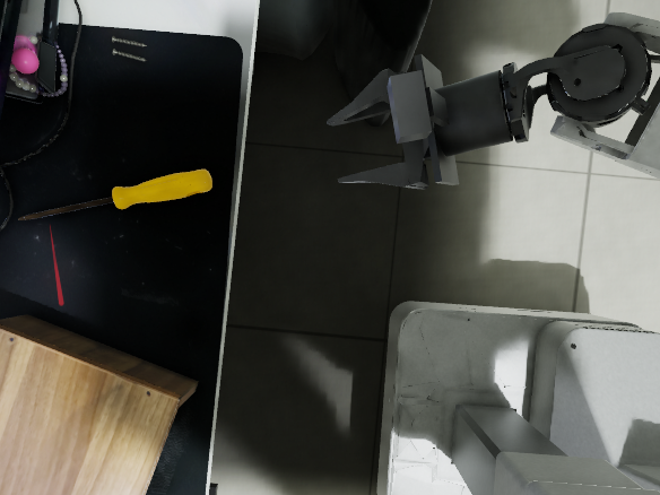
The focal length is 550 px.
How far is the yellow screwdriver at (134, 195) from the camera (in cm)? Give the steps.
Real size ≈ 21.1 cm
Edges: (26, 220), (211, 178)
Apparent size = sqrt((211 - 26)^2 + (220 - 178)^2) = 190 px
Depth = focal length * real size / apparent size = 550 * 21.1 / 190 = 61.1 cm
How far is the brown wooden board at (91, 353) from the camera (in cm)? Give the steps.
Real size ≈ 21.1 cm
Edges: (2, 318), (191, 394)
Apparent size = sqrt((191 - 2)^2 + (394 - 318)^2) = 204 px
Depth = focal length * real size / apparent size = 550 * 21.1 / 204 = 56.9 cm
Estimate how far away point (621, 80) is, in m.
0.378
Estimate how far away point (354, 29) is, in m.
0.953
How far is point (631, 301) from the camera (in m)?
1.339
